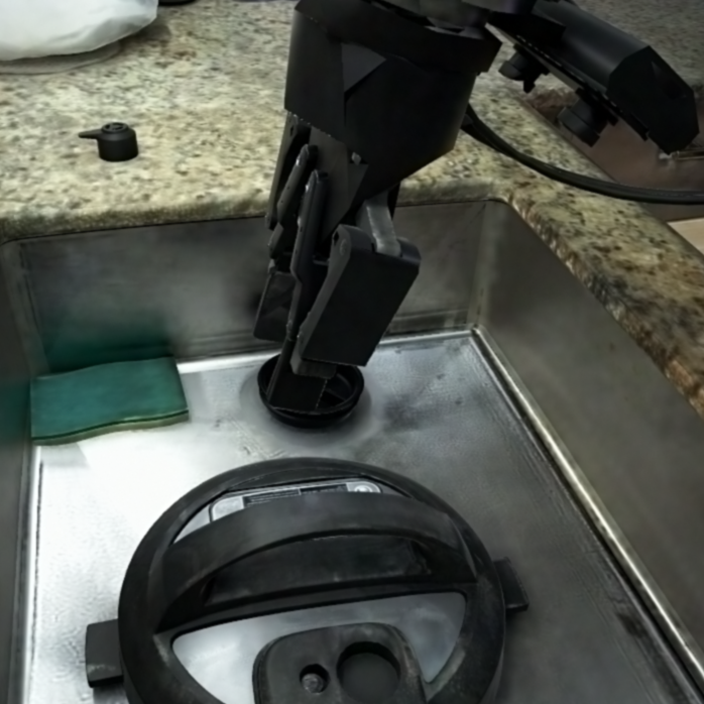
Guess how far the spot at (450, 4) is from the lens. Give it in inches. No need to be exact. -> Close to 11 inches.
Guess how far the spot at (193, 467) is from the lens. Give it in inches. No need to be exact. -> Close to 24 inches.
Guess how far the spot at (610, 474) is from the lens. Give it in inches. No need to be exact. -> Close to 22 inches.
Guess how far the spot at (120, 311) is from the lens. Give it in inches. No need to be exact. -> Close to 26 inches.
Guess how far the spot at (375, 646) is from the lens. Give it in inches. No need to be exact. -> Close to 17 inches.
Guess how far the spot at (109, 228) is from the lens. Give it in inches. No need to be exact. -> Close to 24 inches.
